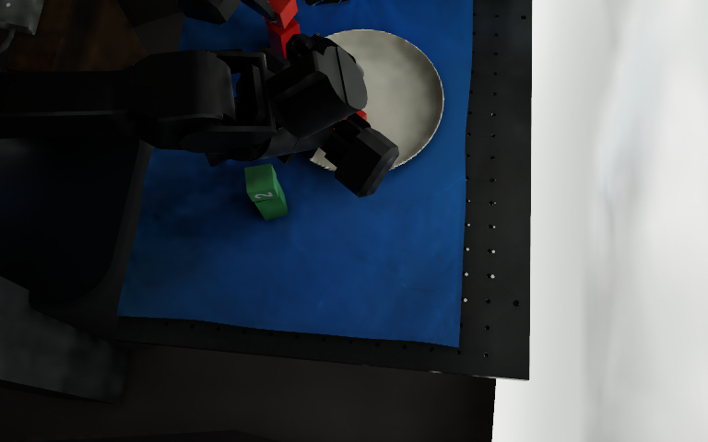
<question>Ranking the spot at pixel (x=421, y=344) and the spot at pixel (x=97, y=57) by distance from the camera, which comes out farther?</question>
<answer>The spot at pixel (x=97, y=57).</answer>
<question>Give the 3D distance separating the green cube @ (x=257, y=176) and the green block @ (x=273, y=208).</question>
<answer>5.8 centimetres.</answer>
<question>Camera-to-green block @ (x=273, y=208) range?</question>
<answer>72.1 centimetres.</answer>
<question>Give the depth of the spot at pixel (x=503, y=325) relative to the camera.</question>
<answer>70.0 centimetres.</answer>
<question>Which one is farther, camera-wise: the spot at pixel (x=203, y=87) or the spot at pixel (x=318, y=323)?</question>
<answer>The spot at pixel (x=318, y=323).</answer>
<question>Camera distance of the green cube @ (x=257, y=176)?</question>
<answer>67.4 centimetres.</answer>
<question>Tell me the distance from the viewpoint to the spot at pixel (x=348, y=319).</question>
<answer>70.5 centimetres.</answer>
